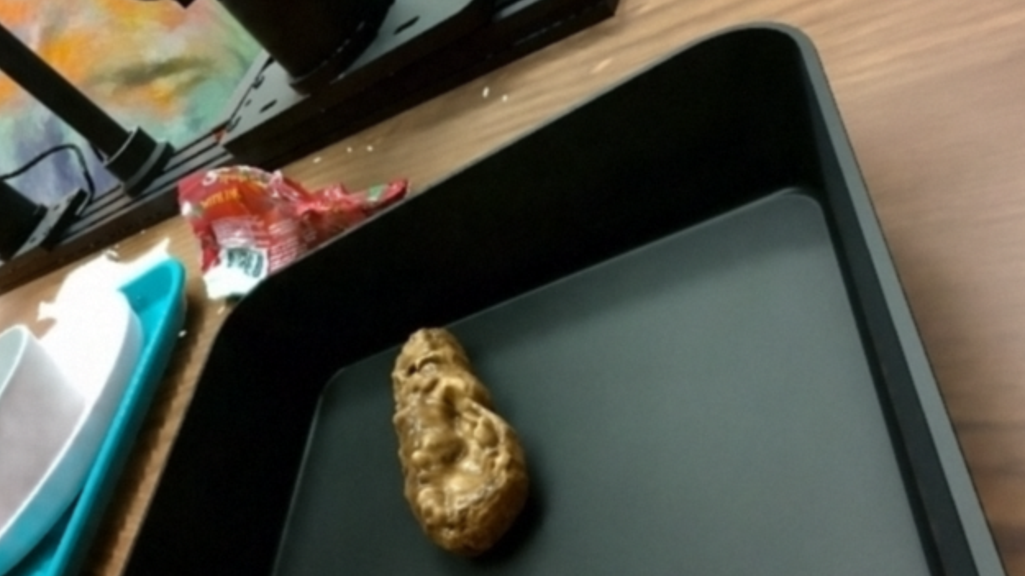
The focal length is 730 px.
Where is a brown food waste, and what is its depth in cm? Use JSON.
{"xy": [458, 509], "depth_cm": 16.4}
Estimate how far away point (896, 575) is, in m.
0.12
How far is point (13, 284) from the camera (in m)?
0.78
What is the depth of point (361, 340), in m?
0.25
